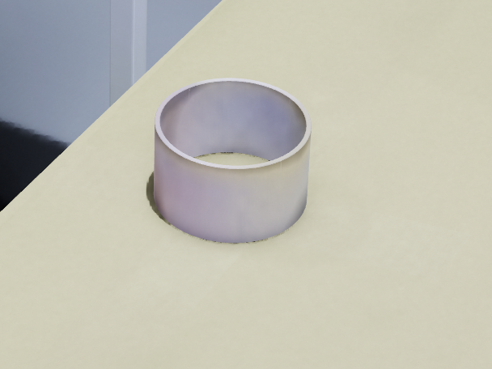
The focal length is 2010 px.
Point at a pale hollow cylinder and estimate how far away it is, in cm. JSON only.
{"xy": [265, 210], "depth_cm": 103.2}
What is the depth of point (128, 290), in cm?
100.7
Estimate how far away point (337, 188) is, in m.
1.081
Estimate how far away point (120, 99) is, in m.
1.153
